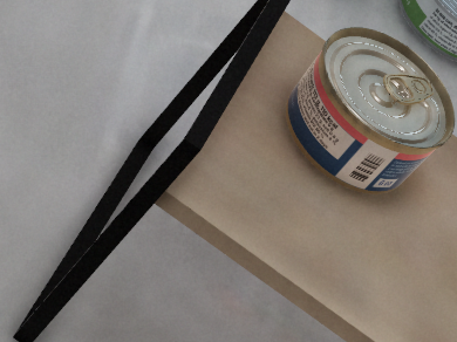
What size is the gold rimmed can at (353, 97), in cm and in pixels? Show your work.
Physical span: about 8.1 cm
Edge pixels: (315, 59), (420, 164)
Apparent span = sqrt((420 - 315)^2 + (164 - 59)^2) = 148 px
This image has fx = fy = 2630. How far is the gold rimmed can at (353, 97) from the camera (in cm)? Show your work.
Depth = focal length * physical span / apparent span = 2630 * 8.1 / 148 = 143.9 cm
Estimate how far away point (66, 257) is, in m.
1.479
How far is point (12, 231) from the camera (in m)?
1.473
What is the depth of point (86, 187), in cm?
153.1
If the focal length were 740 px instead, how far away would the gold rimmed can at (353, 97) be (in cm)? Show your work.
Depth = focal length * physical span / apparent span = 740 * 8.1 / 148 = 40.5 cm
